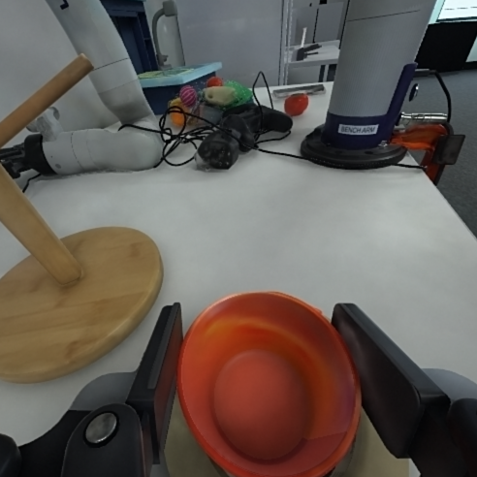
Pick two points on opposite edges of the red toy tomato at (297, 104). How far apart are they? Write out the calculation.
Actual size ≈ 5.8 cm
Endpoints: (284, 104), (308, 104)
Size in the image = 308 − 284 = 24 px
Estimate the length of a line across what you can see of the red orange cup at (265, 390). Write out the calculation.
Actual size ≈ 5.5 cm
Endpoints: (177, 390), (360, 390)
Size in the image = 360 − 177 = 183 px
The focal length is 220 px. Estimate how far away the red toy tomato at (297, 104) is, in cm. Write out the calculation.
Depth = focal length × actual size / size in the image = 220 × 5.8 / 24 = 53.2 cm
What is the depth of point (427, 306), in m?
0.17
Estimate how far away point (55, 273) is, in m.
0.19
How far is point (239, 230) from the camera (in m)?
0.26
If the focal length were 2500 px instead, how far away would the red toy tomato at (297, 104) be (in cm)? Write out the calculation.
Depth = focal length × actual size / size in the image = 2500 × 5.8 / 24 = 604.2 cm
